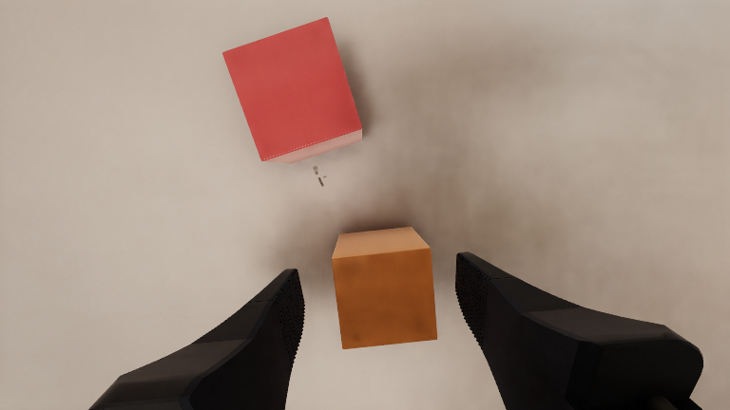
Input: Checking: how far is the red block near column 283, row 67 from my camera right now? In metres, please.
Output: The camera is 0.091 m from the red block near column 283, row 67.
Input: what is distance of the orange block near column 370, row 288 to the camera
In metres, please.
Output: That's 0.103 m.
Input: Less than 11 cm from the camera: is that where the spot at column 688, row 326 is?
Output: No.
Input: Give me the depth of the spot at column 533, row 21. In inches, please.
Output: Close to 5.0 in.
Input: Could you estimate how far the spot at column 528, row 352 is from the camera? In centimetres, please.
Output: 6.7 cm.
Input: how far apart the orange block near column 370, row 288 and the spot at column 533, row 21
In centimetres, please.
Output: Straight line: 15.2 cm.
